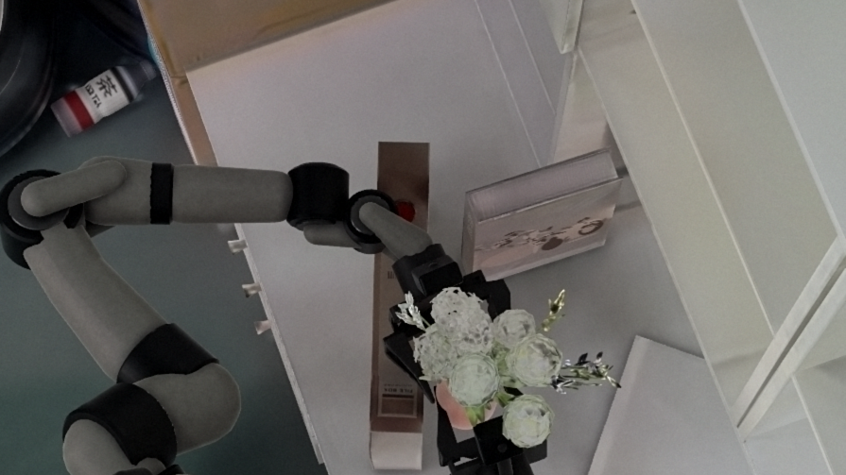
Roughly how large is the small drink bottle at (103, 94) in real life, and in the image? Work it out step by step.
True size ≈ 15.2 cm
Opposite edges: (58, 122), (143, 71)
Size in pixels = √((143 − 58)² + (122 − 71)²) = 99 px
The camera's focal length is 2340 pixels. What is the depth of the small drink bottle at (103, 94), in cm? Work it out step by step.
Distance from the camera = focal length × true size / size in pixels = 2340 × 15.2 / 99 = 359.3 cm
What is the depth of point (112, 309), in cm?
229.7
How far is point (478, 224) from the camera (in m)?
2.494
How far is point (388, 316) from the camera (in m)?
2.394
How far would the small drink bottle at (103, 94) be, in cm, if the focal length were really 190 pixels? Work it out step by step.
Distance from the camera = focal length × true size / size in pixels = 190 × 15.2 / 99 = 29.2 cm
